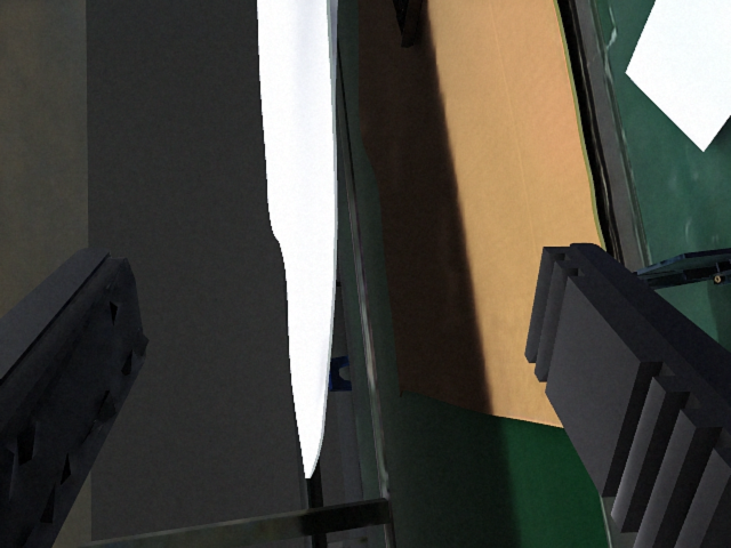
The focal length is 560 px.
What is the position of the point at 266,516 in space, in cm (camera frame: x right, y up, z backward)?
(-18.3, -44.9, -103.5)

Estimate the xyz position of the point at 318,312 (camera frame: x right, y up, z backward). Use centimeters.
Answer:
(-0.9, -0.7, -10.3)

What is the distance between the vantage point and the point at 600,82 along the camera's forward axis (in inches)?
11.13

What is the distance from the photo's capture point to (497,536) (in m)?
0.50

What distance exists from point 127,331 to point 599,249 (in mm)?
57

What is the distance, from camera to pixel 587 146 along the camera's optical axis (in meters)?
0.30

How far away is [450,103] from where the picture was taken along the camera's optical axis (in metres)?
0.50

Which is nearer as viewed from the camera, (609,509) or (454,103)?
(609,509)

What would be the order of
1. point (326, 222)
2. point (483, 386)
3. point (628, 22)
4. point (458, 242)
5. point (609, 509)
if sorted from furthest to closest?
point (458, 242)
point (483, 386)
point (609, 509)
point (628, 22)
point (326, 222)

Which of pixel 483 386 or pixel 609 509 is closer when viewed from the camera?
pixel 609 509

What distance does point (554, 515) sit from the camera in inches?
15.56

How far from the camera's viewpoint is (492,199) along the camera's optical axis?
427 millimetres

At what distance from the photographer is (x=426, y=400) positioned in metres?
0.70

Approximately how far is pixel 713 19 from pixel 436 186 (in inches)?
14.88

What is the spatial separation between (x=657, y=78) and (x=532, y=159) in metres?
0.12

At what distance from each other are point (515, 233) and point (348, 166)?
0.86 metres

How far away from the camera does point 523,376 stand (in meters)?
0.40
